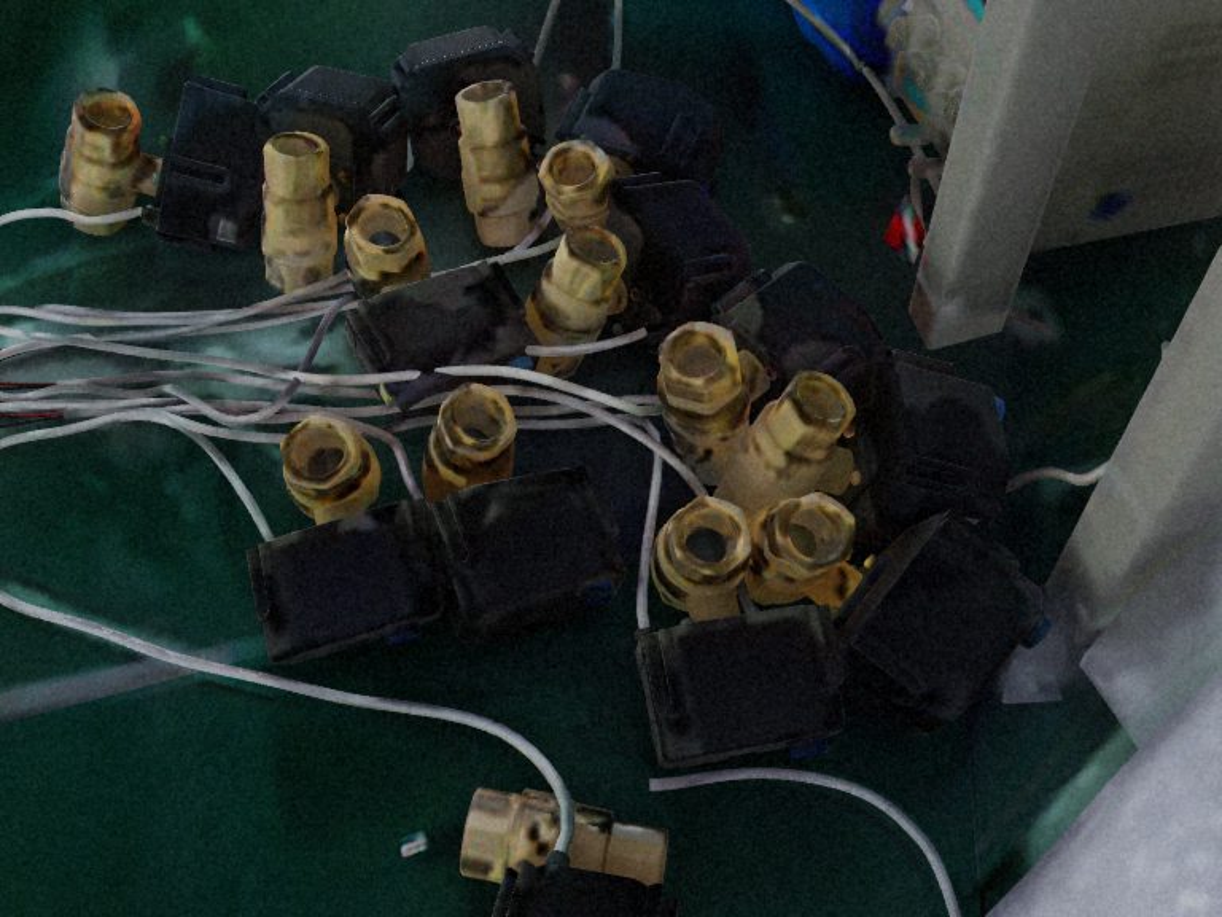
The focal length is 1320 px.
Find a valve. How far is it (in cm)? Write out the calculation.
Location: (915, 682)
Opposite edges: (809, 495), (983, 687)
Span in the image = √((983 - 809)² + (687 - 495)²) = 259 px
Actual span ≈ 8.6 cm
Depth = focal length × actual span / span in the image = 1320 × 8.6 / 259 = 43.8 cm
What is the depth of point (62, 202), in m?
0.626
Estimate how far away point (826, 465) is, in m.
0.497
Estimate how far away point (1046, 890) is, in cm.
38.3
